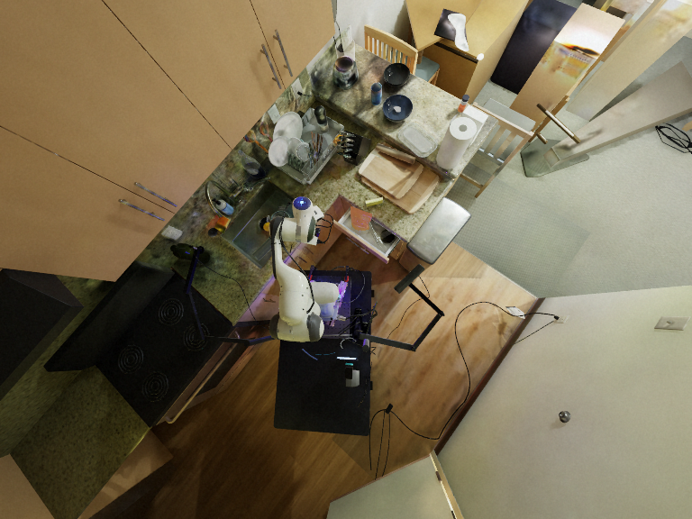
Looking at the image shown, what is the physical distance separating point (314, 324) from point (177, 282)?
126.3cm

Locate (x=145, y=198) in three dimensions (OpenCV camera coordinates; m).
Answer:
(-0.804, -0.244, 1.043)

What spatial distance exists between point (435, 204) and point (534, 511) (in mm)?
1571

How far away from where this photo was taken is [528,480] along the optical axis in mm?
1245

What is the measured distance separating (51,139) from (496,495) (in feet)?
7.575

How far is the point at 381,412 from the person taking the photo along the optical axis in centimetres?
223.9

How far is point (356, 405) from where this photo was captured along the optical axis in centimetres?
159.5

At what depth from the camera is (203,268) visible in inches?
69.35

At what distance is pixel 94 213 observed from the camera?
0.914m

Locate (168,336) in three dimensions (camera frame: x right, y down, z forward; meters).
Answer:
(-1.149, 0.497, 1.679)

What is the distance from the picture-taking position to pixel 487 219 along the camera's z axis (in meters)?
2.476

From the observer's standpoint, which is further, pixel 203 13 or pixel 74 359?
pixel 74 359

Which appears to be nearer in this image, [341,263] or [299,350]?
[299,350]

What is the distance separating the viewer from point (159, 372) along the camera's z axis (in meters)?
1.630

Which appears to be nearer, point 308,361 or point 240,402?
point 308,361

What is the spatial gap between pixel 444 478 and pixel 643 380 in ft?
4.357

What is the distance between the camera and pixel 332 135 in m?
1.834
